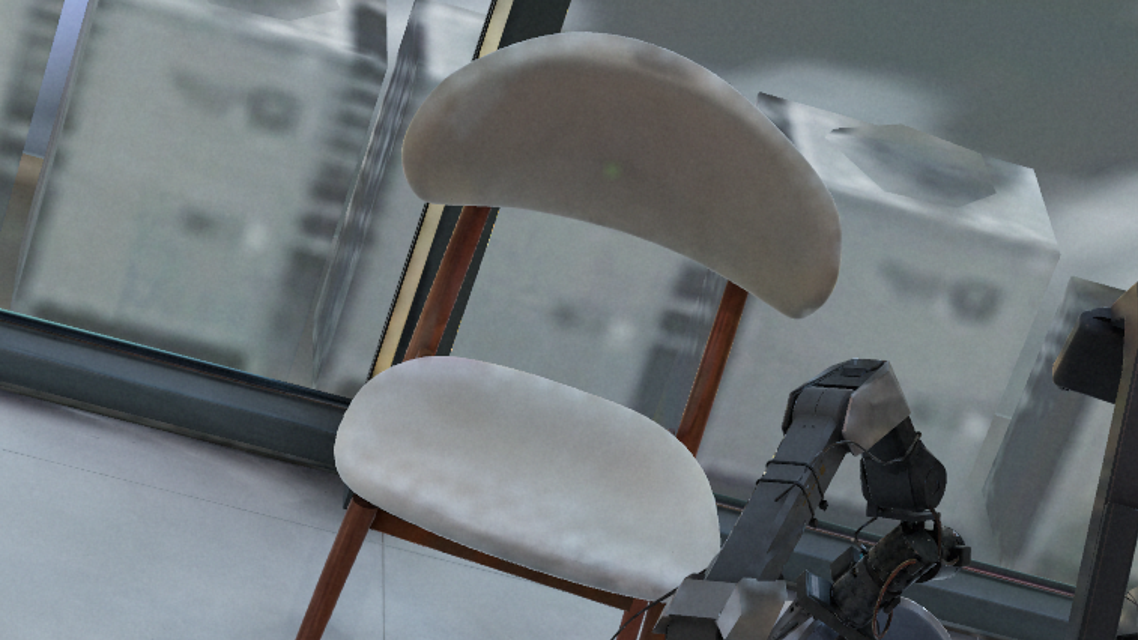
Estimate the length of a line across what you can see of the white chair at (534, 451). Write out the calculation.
Real size ≈ 40.2 cm
Edge pixels: (350, 404), (713, 498)
Size in the image = √((713 - 350)² + (498 - 404)²) = 375 px
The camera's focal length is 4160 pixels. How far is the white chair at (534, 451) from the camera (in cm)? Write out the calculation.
Depth = focal length × real size / size in the image = 4160 × 40.2 / 375 = 446.0 cm
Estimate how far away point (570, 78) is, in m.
4.427
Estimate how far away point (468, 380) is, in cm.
448.9
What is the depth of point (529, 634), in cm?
497.1
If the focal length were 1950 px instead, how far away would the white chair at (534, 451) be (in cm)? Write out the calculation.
Depth = focal length × real size / size in the image = 1950 × 40.2 / 375 = 209.0 cm
